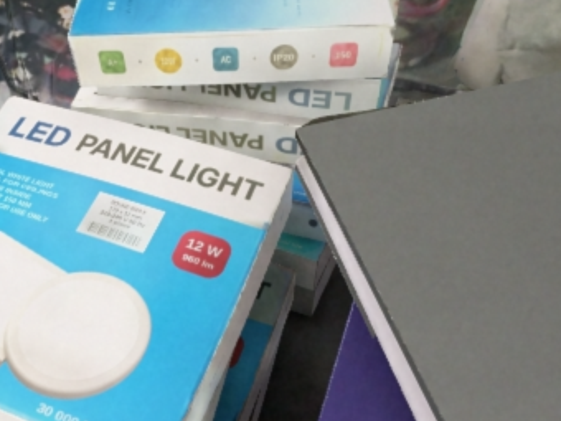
Seen from the camera, pixel (457,271) lies at a depth of 25 centimetres.
The distance of pixel (27,301) from pixel (459,281) is about 19 centimetres.
The camera's distance to pixel (380,197) comes out to 28 centimetres.
